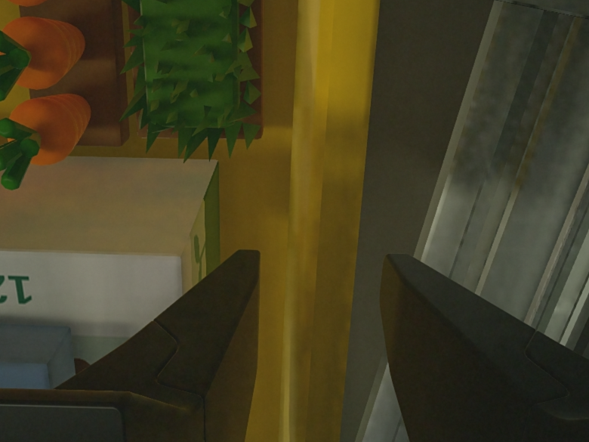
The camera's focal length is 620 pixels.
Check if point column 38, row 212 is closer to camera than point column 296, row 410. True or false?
False

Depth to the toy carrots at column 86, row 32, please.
138 mm

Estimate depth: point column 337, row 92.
70 mm

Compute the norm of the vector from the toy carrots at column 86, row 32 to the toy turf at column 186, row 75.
29 mm

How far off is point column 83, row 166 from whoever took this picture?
150 mm

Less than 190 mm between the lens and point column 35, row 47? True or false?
True

